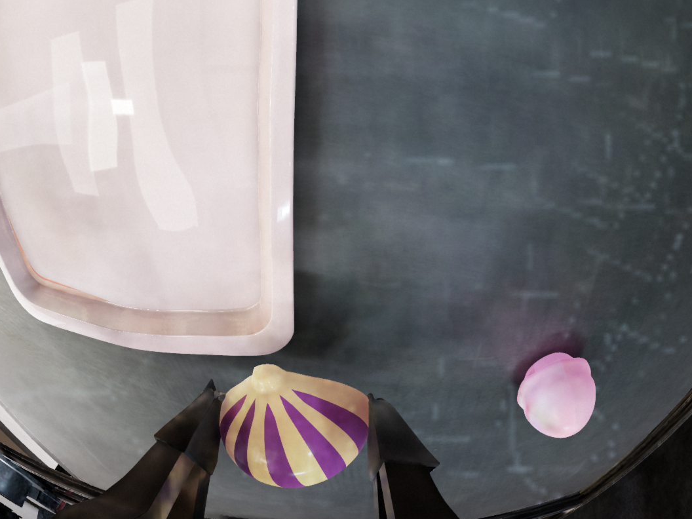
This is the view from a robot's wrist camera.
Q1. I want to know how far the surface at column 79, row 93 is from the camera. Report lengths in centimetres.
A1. 8.2 centimetres

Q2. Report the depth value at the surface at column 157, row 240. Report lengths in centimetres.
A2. 11.4 centimetres

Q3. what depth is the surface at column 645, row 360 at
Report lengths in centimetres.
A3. 17.6 centimetres

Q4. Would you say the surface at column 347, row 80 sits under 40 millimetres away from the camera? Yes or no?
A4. no

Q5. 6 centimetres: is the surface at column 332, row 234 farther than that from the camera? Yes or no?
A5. yes

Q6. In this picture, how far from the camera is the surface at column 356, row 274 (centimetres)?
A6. 12.7 centimetres

